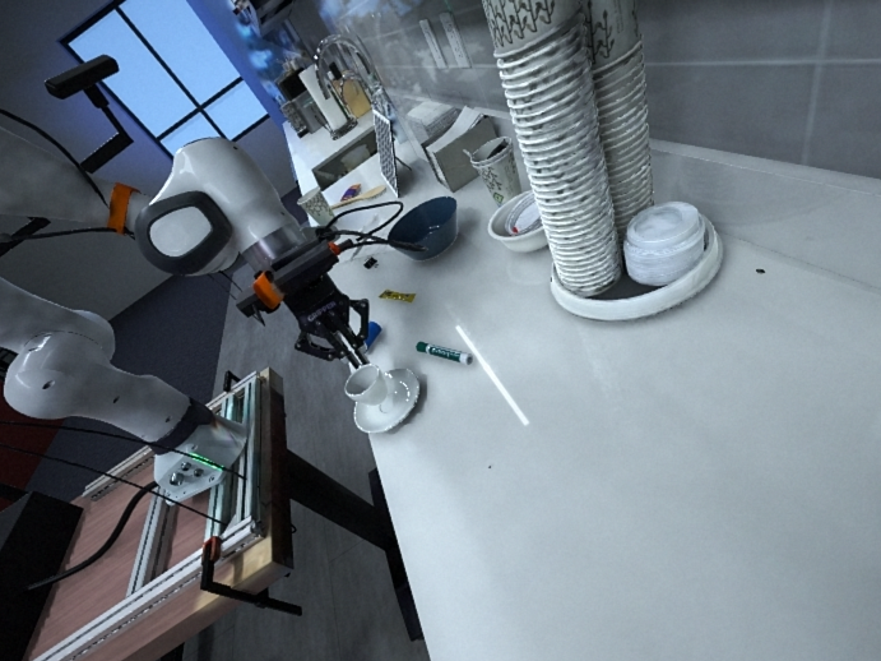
* **3D distance between the round tray located at (640, 301) and the paper cup located at (496, 175):** 44.9 cm
* **larger camera distance the white small cup located at (370, 391) or the paper cup located at (496, 175):** the paper cup
* **the white small cup located at (370, 391) aperture needed:** 6.4 cm
